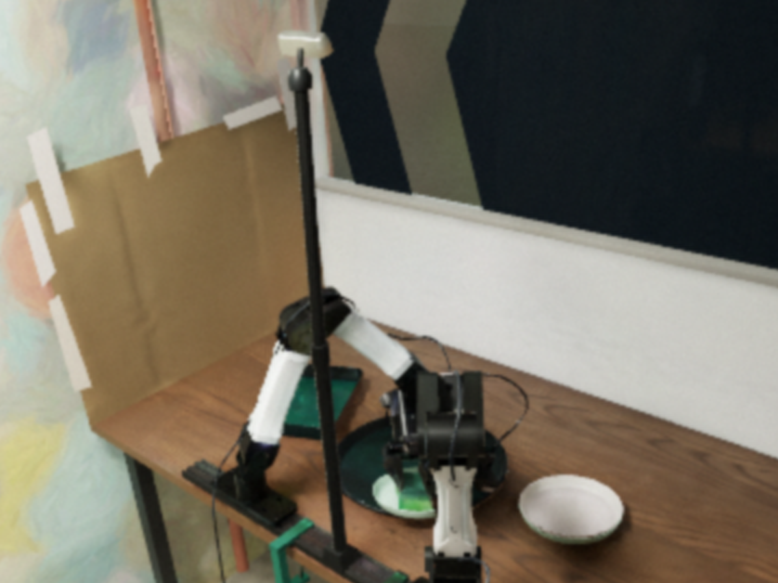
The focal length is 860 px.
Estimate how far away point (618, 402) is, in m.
1.935
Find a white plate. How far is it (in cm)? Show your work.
Pixel: (549, 508)
Endpoints: (520, 507), (621, 507)
Apparent span = 621 - 520 = 101 px
True span ≈ 18.3 cm
Distance from the camera = focal length * true span / apparent span = 860 * 18.3 / 101 = 155.8 cm
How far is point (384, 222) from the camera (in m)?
2.235
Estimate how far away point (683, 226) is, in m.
1.698
